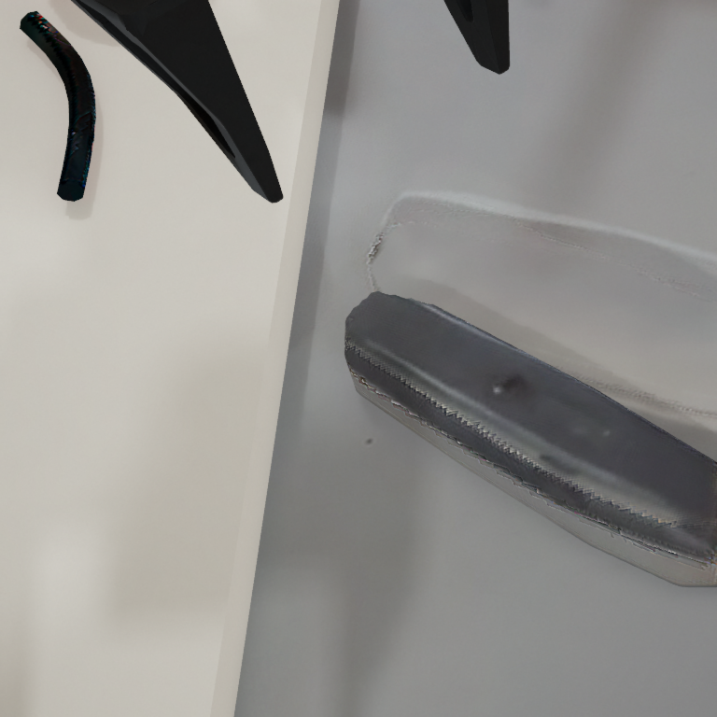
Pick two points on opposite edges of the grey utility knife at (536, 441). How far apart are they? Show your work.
True size ≈ 3.5 cm
Endpoints: (506, 493), (575, 378)
Size in the image = sqrt((575 - 506)^2 + (493 - 378)^2) = 134 px
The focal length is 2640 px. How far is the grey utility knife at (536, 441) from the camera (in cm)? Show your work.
Depth = focal length * true size / size in the image = 2640 * 3.5 / 134 = 69.0 cm
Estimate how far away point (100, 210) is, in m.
0.790
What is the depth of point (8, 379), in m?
0.746
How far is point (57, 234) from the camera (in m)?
0.786
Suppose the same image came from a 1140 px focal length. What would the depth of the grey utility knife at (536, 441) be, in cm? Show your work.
Depth = focal length * true size / size in the image = 1140 * 3.5 / 134 = 29.8 cm
